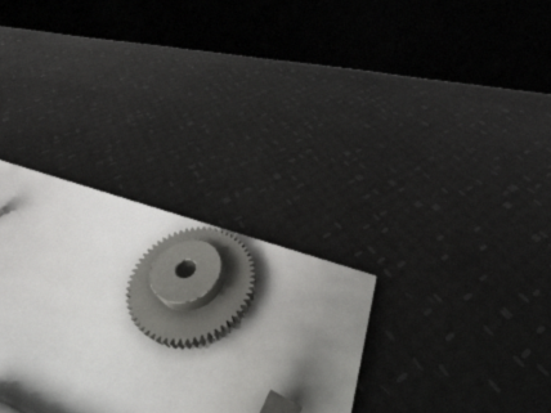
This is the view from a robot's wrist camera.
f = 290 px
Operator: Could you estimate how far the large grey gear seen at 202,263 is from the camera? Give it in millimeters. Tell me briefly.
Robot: In camera coordinates, the large grey gear seen at 202,263 has a depth of 136 millimeters.
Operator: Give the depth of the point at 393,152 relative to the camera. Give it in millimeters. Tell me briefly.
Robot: From the viewpoint of this photo, the point at 393,152 is 222 millimeters away.
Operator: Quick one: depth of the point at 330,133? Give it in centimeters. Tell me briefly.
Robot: From where the picture was taken, the point at 330,133 is about 23.8 centimeters away.
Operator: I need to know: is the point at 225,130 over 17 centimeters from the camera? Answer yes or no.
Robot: yes
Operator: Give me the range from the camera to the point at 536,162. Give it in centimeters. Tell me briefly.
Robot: Seen from the camera, the point at 536,162 lies at a depth of 20.9 centimeters.
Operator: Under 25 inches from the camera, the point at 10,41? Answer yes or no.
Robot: yes
